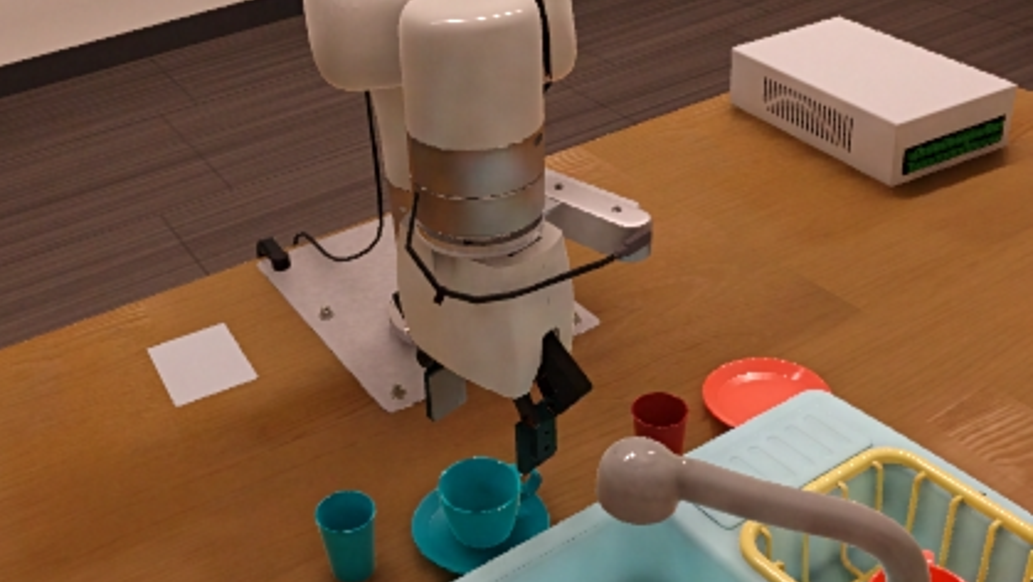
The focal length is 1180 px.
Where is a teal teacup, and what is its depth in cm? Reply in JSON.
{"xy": [472, 494], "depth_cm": 86.6}
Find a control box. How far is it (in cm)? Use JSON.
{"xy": [933, 102], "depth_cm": 120.7}
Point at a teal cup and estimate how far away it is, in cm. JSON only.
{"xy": [353, 533], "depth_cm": 79.8}
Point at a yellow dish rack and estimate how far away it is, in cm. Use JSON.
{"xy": [935, 474], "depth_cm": 71.0}
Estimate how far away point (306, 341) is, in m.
1.091
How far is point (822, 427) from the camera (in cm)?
76.4
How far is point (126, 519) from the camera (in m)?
0.910
